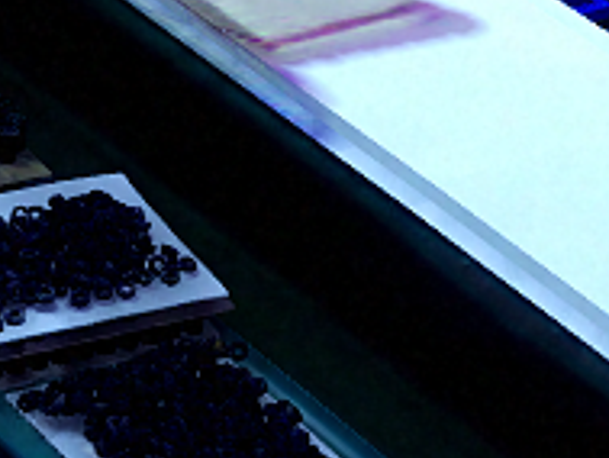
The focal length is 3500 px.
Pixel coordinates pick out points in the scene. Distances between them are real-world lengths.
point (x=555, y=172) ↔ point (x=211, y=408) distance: 0.49 m.
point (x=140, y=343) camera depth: 4.36 m.
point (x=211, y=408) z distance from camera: 4.13 m.
